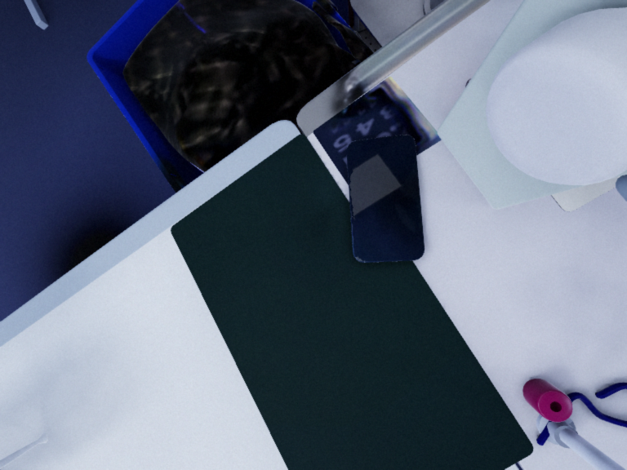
Between the dark blue cord near 582,396 and the small magenta spool near 544,400, how far is it (centimeters)? Tell me briefly.
Roughly 4.8 centimeters in a straight line.
Say the depth of the spot at 316,74. Measure in centimeters. Tell me briefly.
About 58.0 centimeters.
Any idea how far the spot at 501,293 is from the dark phone near 400,231 (centimeters)? Tell me briefly.
About 13.1 centimeters apart.
Can you measure the spot at 415,141 to the spot at 606,339 (centimeters)? Tell me briefly.
~29.4 centimeters
What's the camera depth reading for the small magenta spool near 544,400 (centimeters)? Tell me briefly.
Looks like 24.5 centimeters.
Of the two, the dark phone near 400,231 and the spot at 203,290, which is closest to the camera? Answer in a sentence.
That would be the dark phone near 400,231.
i need the depth for the dark blue cord near 582,396
Measure in centimeters. Answer in a sentence.
It's about 25.3 centimeters away.
How far is the spot at 501,293 from me, looking through this camera (centimeters)? Tell me briefly.
27.8 centimeters, roughly.
